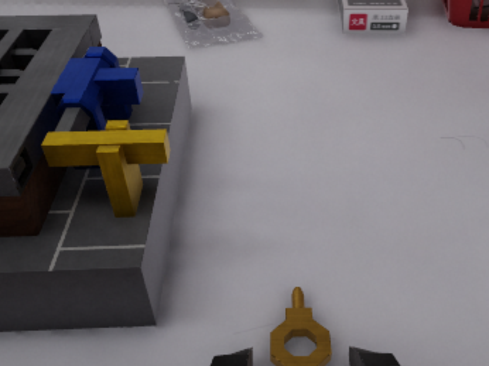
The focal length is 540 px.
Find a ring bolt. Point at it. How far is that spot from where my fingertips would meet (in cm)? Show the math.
Where the fingertips would meet: pixel (299, 351), depth ≈ 23.0 cm
Ring bolt: pixel (317, 332), depth ≈ 23.5 cm
Ahead = object depth - fingertip depth = 23.5 - 23.0 = 0.5 cm
Right of the fingertips ≈ 0.8 cm
Down from the fingertips ≈ -0.7 cm
Total distance = √(ahead² + right² + down²) = √(0.5² + 0.8² + (-0.7)²) = 1.2 cm
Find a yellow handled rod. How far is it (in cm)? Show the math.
Pixel: (61, 153)
Edge pixels: (45, 137), (167, 137)
Apparent size = 167 - 45 = 122 px
Physical size ≈ 5.1 cm
Distance = focal length · physical size / apparent size = 540 · 5.1 / 122 = 22.6 cm
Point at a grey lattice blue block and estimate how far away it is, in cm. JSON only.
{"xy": [10, 108], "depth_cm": 23.9}
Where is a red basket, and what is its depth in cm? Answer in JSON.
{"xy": [457, 16], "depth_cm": 48.5}
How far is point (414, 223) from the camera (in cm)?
29.6
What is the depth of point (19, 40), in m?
0.296
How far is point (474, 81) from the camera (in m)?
0.417
